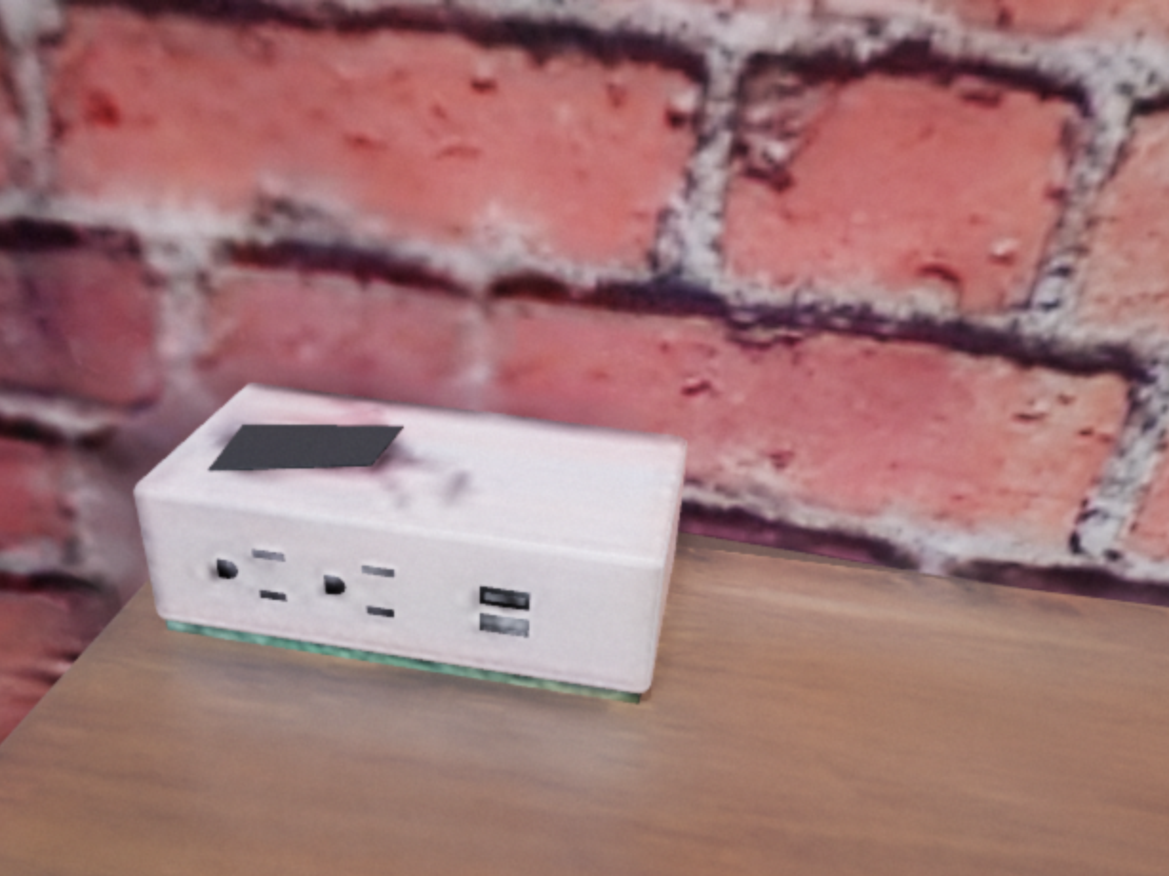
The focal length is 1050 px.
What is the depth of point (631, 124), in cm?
28.7
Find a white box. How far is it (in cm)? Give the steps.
Location: (280, 534)
Endpoints: (135, 487), (671, 572)
Span in pixels = sqrt((671 - 135)^2 + (572 - 487)^2) = 543 px
Actual span ≈ 14.0 cm
Depth = focal length * actual span / span in pixels = 1050 * 14.0 / 543 = 27.1 cm
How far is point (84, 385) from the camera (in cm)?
36.0
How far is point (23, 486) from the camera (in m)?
0.387
